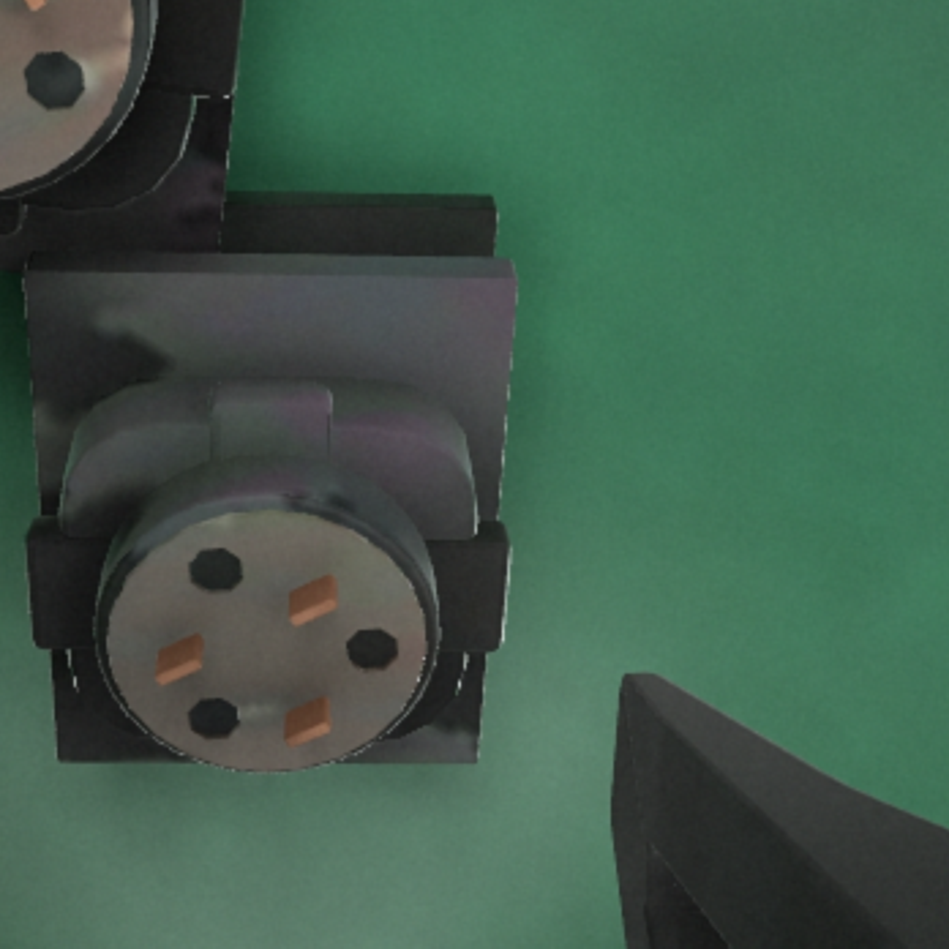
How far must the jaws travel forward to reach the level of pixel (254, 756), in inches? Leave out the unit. 0.3
